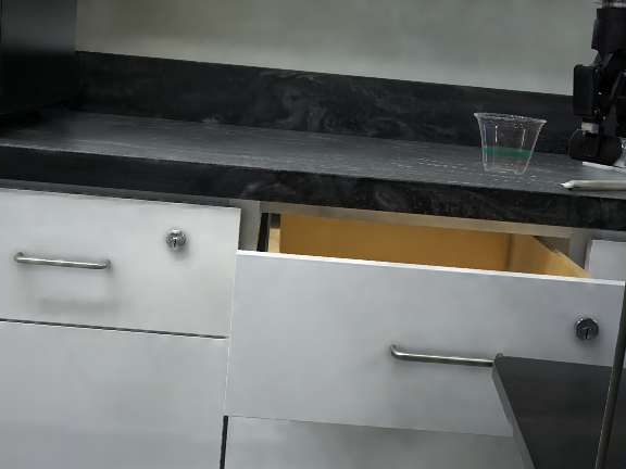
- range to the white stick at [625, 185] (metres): 1.38
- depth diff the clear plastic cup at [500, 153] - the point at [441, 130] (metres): -0.43
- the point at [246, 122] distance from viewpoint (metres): 1.88
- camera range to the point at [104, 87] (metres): 1.86
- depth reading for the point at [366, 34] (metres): 1.87
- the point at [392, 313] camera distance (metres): 1.04
